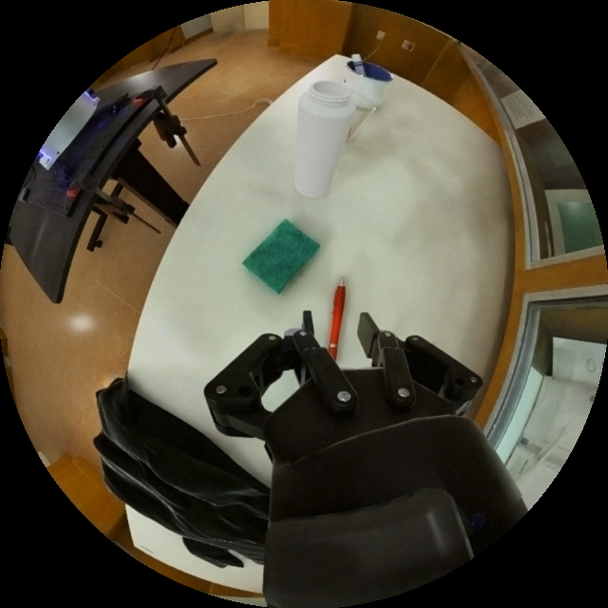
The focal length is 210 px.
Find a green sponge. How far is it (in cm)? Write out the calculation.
Location: (280, 249)
Endpoints: (265, 240), (299, 271)
Size in the image = √((299 − 265)² + (271 − 240)²) = 46 px
Physical size ≈ 5.7 cm
Depth = focal length × physical size ÷ size in the image = 210 × 5.7 ÷ 46 = 26.0 cm
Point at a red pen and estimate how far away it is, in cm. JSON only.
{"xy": [337, 316], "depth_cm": 25.8}
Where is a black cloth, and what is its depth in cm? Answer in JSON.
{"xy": [222, 509], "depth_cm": 20.4}
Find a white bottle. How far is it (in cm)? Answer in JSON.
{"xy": [323, 141], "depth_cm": 15.8}
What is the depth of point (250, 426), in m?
0.071
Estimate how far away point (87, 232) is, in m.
0.898
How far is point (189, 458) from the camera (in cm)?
18.4
